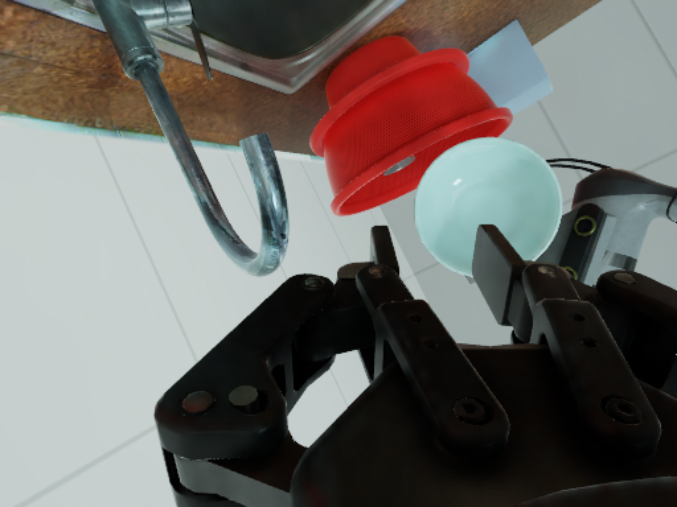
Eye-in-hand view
[request] So which is further, the red tub at <345, 86> or the faucet handle at <175, 12>? Tell me briefly.
[reply] The red tub, by depth.
[request] What's the depth of the silver faucet at <123, 13> in this frame? No need to be exact. Tell me briefly.
[reply] 0.44 m, roughly.
[request] Tell me by how much the point at <355, 134> is farther from the camera than the point at <210, 396>. No need to be exact. Tell me briefly.
[reply] About 0.69 m.
[request] Which is closer to the camera if you compare the point at <507, 247> and the point at <492, 57>? Tell me briefly.
[reply] Should be the point at <507, 247>.
[request] Is the point at <579, 332> in front of the point at <292, 93>, as seen from the camera?
[reply] Yes.
[request] Need depth of the point at <344, 207> from the camera. No need to be exact. Tell me briefly.
[reply] Looks like 0.97 m.
[request] Between the faucet handle at <175, 12> and the red tub at <345, 86>, how far is it? No need to be exact. Tell me briefly.
[reply] Close to 0.42 m.
